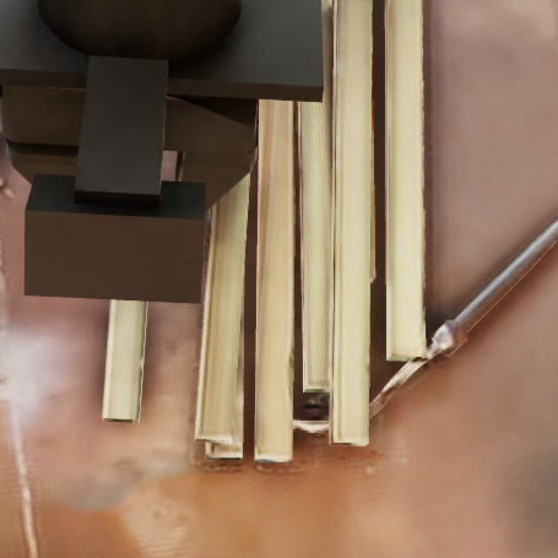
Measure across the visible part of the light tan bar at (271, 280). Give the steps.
Real size ~ 1.2 cm
Endpoints: (256, 280), (294, 281)
Size in the image = sqrt((294 - 256)**2 + (281 - 280)**2) = 38 px
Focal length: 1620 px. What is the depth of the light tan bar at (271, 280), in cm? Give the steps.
Depth = focal length * real size / size in the image = 1620 * 1.2 / 38 = 51.2 cm
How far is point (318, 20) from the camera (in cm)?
45.6
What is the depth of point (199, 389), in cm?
51.7
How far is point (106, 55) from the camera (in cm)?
43.4
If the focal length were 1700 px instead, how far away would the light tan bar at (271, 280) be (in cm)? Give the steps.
Depth = focal length * real size / size in the image = 1700 * 1.2 / 38 = 53.7 cm
